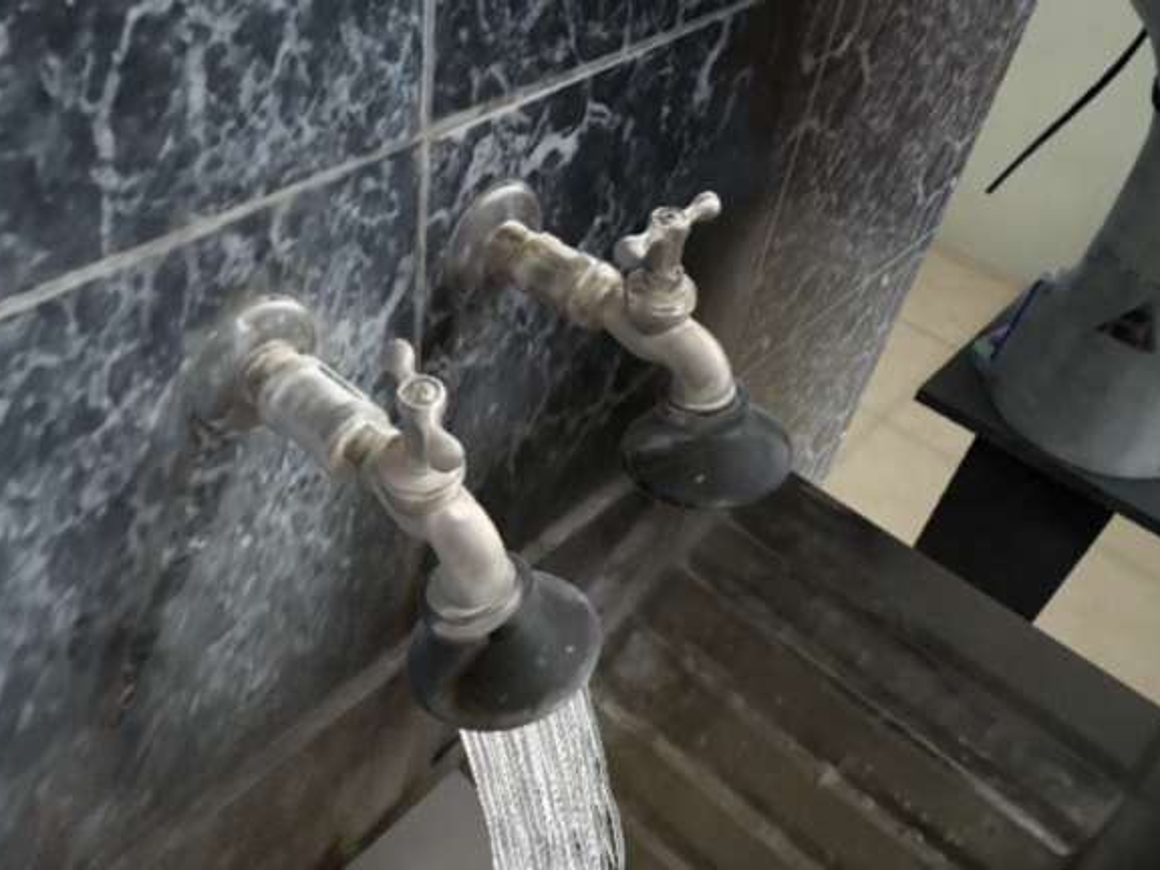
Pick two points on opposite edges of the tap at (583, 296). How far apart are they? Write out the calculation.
Actual span ≈ 18.3 cm
Edges: (485, 191), (767, 493)
Span in the image = √((767 − 485)² + (493 − 191)²) = 413 px
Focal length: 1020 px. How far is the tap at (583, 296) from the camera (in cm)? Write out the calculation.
Depth = focal length × actual span ÷ span in the image = 1020 × 18.3 ÷ 413 = 45.2 cm
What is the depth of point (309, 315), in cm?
41.9
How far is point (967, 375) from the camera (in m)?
0.797
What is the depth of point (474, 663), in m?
0.354
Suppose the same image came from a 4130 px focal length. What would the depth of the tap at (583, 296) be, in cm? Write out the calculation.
Depth = focal length × actual span ÷ span in the image = 4130 × 18.3 ÷ 413 = 183.0 cm
